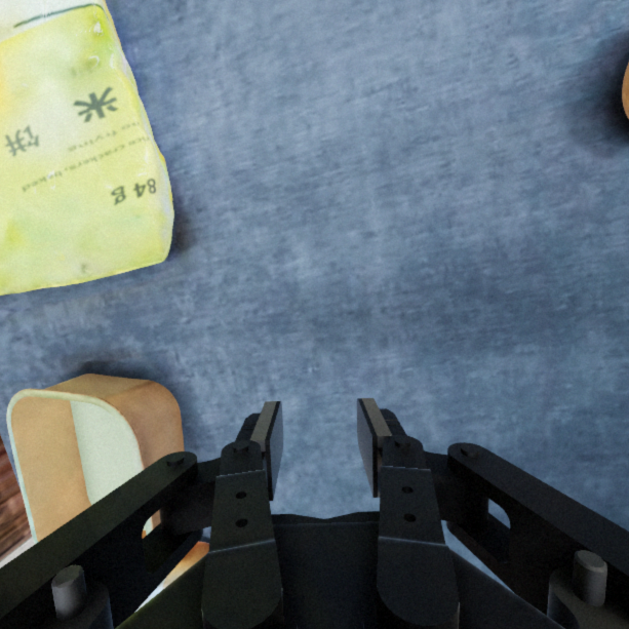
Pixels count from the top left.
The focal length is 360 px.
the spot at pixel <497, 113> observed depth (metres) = 0.198
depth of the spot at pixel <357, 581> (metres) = 0.065
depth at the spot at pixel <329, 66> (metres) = 0.213
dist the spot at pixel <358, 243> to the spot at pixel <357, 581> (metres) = 0.192
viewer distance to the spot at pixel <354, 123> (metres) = 0.217
